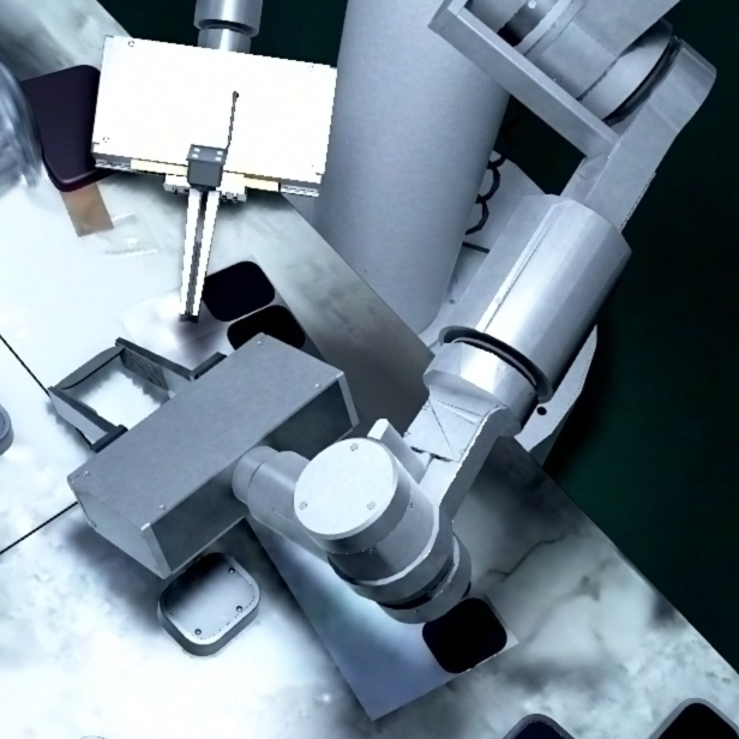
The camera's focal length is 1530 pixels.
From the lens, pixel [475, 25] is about 33.5 inches away.
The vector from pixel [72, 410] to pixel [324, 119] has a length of 10.8 inches.
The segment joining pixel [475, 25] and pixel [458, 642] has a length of 15.7 inches.
